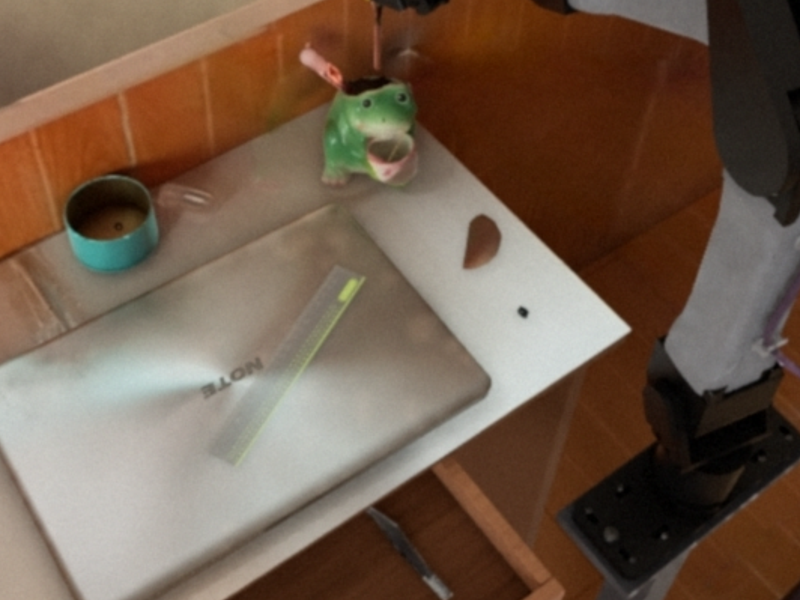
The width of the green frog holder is 0.092 metres.
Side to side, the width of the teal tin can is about 0.075 metres.
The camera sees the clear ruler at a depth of 0.947 metres.
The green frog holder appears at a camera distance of 1.077 metres.
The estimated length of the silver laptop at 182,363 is 0.361 metres.
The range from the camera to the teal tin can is 1.052 metres.
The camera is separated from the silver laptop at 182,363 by 0.938 metres.
